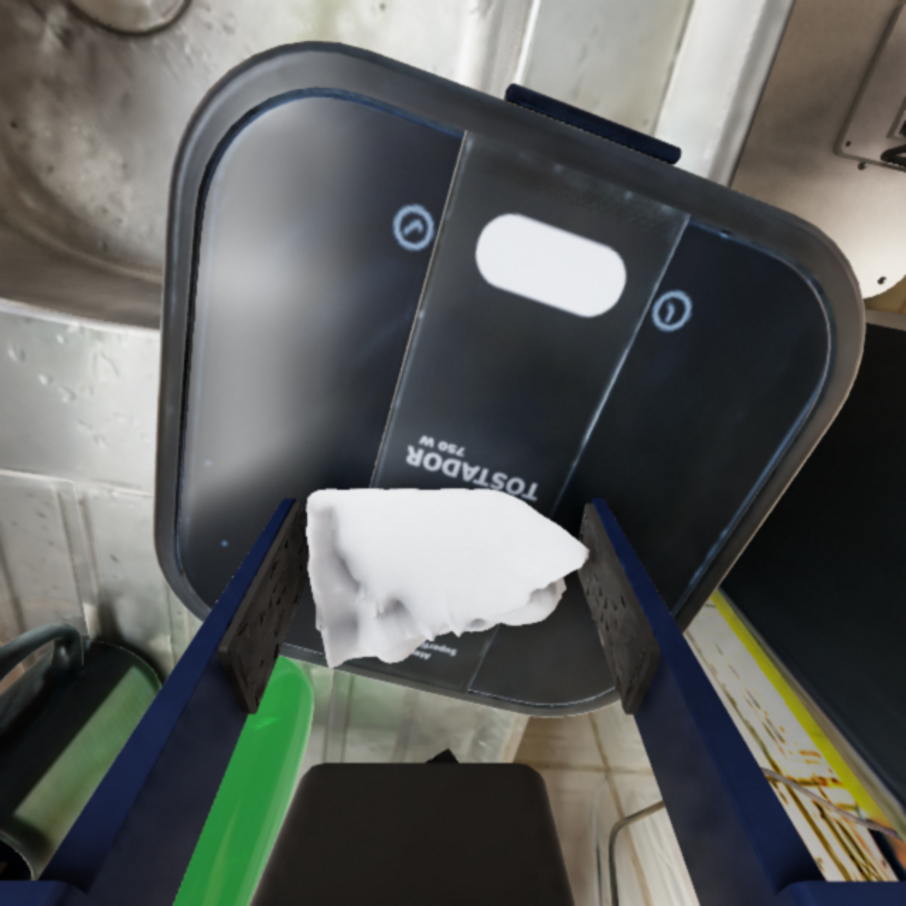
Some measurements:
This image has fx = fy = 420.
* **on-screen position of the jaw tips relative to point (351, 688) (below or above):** above
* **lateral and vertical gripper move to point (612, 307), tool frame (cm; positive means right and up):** (4.8, 6.7)
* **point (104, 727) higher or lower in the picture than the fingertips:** lower
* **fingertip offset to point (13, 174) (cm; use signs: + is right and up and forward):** (-26.4, 10.6, 20.3)
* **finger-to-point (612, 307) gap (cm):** 8.4
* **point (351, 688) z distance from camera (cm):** 28.9
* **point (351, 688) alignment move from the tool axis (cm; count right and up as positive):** (-6.6, -19.3)
